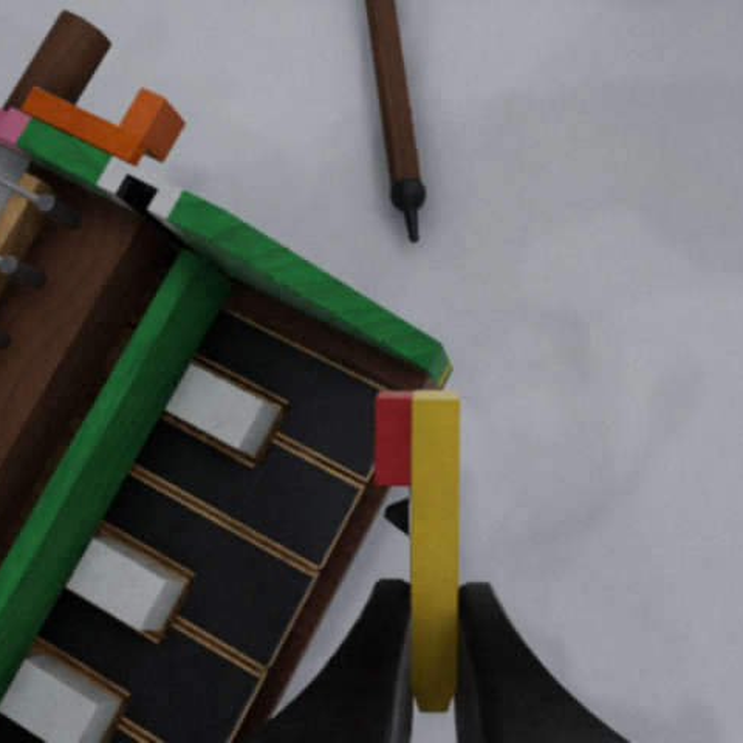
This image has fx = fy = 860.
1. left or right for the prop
left
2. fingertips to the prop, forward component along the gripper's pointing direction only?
20.1cm
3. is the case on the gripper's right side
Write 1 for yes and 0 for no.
0
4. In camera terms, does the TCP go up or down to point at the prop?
up
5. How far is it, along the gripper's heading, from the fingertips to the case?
7.8cm
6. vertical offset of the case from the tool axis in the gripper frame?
up 5.9cm
